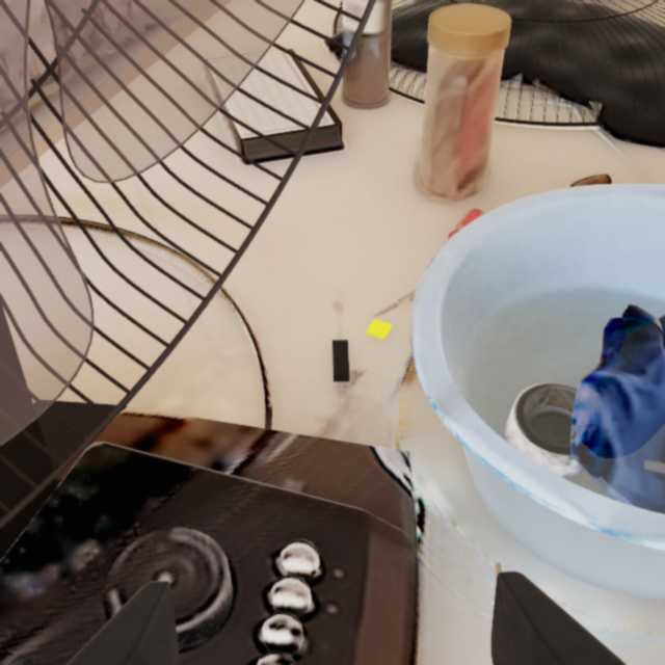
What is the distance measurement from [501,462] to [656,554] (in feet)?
0.281

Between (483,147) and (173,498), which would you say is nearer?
(173,498)

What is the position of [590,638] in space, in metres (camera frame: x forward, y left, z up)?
(0.085, -0.027, -0.032)

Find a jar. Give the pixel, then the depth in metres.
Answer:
(450, 154), 0.695 metres

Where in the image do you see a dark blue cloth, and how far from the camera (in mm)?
(629, 354), 459 mm

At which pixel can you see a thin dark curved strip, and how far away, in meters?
[250,331], 0.578 meters

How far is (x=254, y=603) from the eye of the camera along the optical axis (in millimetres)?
362

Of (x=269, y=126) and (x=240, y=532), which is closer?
(x=240, y=532)

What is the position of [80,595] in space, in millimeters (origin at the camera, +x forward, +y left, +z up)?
(348, 109, -114)

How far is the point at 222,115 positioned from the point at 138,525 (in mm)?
545

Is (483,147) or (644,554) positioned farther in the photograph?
(483,147)

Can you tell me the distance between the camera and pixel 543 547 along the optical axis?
0.430m

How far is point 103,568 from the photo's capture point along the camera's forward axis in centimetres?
35.8

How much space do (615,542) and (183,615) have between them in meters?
0.200

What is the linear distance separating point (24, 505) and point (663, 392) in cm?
33.2

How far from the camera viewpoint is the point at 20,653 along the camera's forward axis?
32.7 centimetres

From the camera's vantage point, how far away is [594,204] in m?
0.524

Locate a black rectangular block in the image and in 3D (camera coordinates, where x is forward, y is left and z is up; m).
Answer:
[344, 372], at (0.550, -0.008, -0.027)

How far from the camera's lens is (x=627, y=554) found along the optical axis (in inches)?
15.04

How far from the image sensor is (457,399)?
392 mm

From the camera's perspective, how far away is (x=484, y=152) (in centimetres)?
70.3
